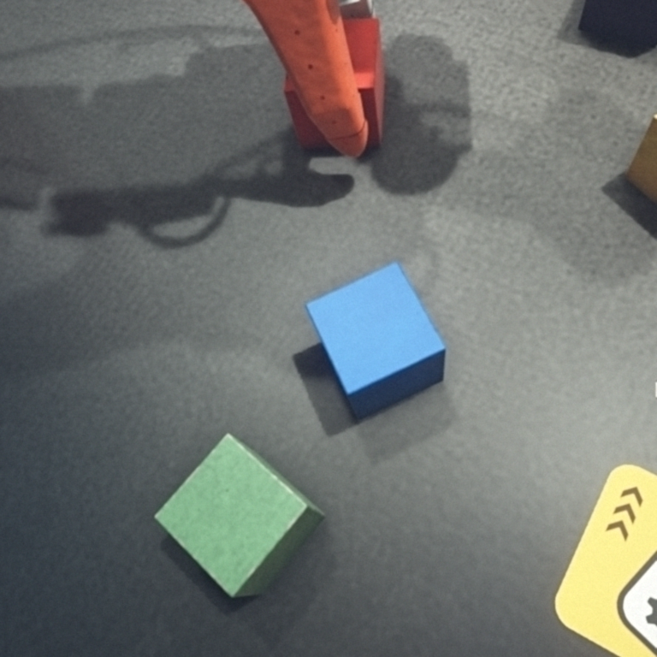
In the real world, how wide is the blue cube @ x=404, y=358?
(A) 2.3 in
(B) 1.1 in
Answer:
(B) 1.1 in
